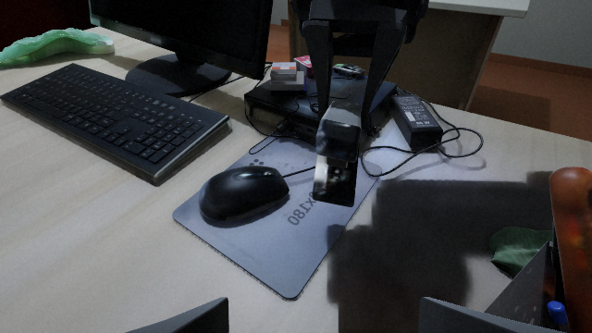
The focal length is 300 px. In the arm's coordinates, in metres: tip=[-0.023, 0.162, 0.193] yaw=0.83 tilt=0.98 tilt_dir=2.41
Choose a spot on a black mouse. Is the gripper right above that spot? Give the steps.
Black mouse: at (229, 198)
Going straight down, the gripper lands: below the image
Error right in the image ≈ -0.083 m
Error up in the image ≈ 0.177 m
Image right, in the arm's axes = (cos(yaw), sin(yaw)) = (cos(0.83), sin(0.83)) = (0.675, 0.738)
Image up, in the arm's axes = (-sin(yaw), cos(yaw)) = (-0.738, 0.675)
Move = error right * image right + error up * image up = -0.083 * (0.675, 0.738) + 0.177 * (-0.738, 0.675) = (-0.187, 0.058) m
New position = tip + move = (-0.023, 0.162) + (-0.187, 0.058) = (-0.210, 0.220) m
Distance to move = sqrt((-0.187)^2 + 0.058^2) = 0.196 m
Lined up (within 0.02 m)? 0.196 >= 0.02, so no
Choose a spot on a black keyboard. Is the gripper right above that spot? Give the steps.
Black keyboard: at (163, 128)
Going straight down, the gripper lands: below the image
Error right in the image ≈ -0.213 m
Error up in the image ≈ 0.337 m
Image right, in the arm's axes = (cos(yaw), sin(yaw)) = (cos(0.83), sin(0.83)) = (0.675, 0.738)
Image up, in the arm's axes = (-sin(yaw), cos(yaw)) = (-0.738, 0.675)
Move = error right * image right + error up * image up = -0.213 * (0.675, 0.738) + 0.337 * (-0.738, 0.675) = (-0.392, 0.070) m
New position = tip + move = (-0.023, 0.162) + (-0.392, 0.070) = (-0.415, 0.232) m
Distance to move = sqrt((-0.392)^2 + 0.070^2) = 0.398 m
Lined up (within 0.02 m)? 0.398 >= 0.02, so no
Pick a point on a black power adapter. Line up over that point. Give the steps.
Black power adapter: at (403, 104)
Going straight down, the gripper lands: below the image
Error right in the image ≈ 0.157 m
Error up in the image ≈ 0.374 m
Image right, in the arm's axes = (cos(yaw), sin(yaw)) = (cos(0.83), sin(0.83)) = (0.675, 0.738)
Image up, in the arm's axes = (-sin(yaw), cos(yaw)) = (-0.738, 0.675)
Move = error right * image right + error up * image up = 0.157 * (0.675, 0.738) + 0.374 * (-0.738, 0.675) = (-0.170, 0.368) m
New position = tip + move = (-0.023, 0.162) + (-0.170, 0.368) = (-0.193, 0.530) m
Distance to move = sqrt((-0.170)^2 + 0.368^2) = 0.405 m
Lined up before moving (within 0.02 m)? 0.405 >= 0.02, so no
